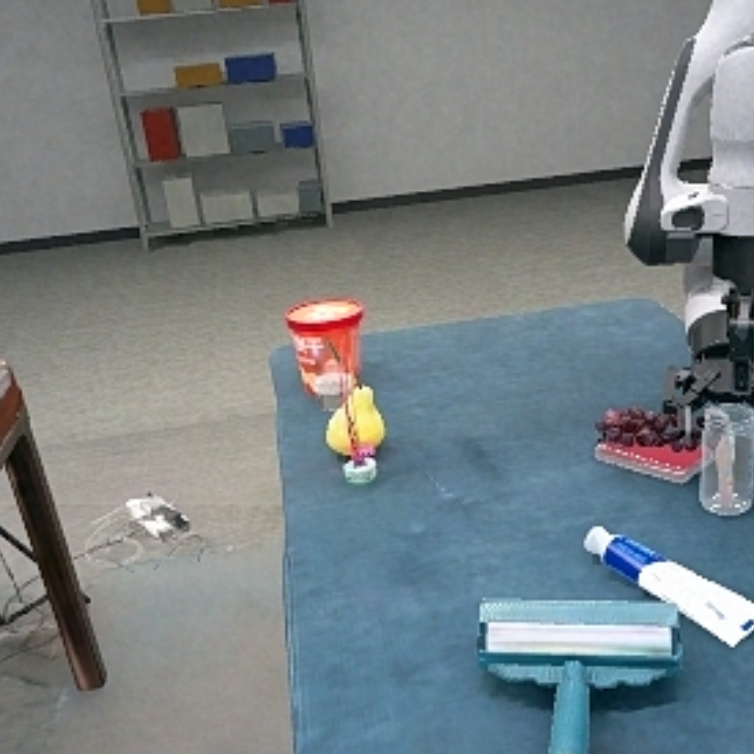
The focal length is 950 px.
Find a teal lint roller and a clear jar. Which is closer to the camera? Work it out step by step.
Teal lint roller: pixel (579, 651), depth ≈ 81.2 cm
Clear jar: pixel (730, 492), depth ≈ 104.3 cm
Comparison: 81.2 < 104.3
Answer: teal lint roller
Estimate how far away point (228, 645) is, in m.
2.18
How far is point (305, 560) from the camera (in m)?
1.05
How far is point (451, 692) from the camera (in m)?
0.83
